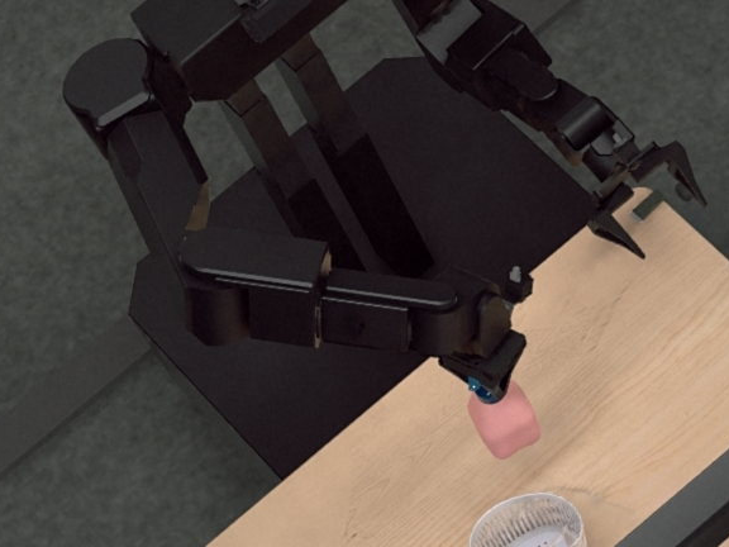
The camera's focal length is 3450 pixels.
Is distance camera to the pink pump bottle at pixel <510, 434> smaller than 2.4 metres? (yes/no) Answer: No.
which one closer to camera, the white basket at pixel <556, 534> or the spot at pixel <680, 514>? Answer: The spot at pixel <680, 514>.
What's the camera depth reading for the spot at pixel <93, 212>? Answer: 5.49 metres.
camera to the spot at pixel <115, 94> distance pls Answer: 4.15 metres.
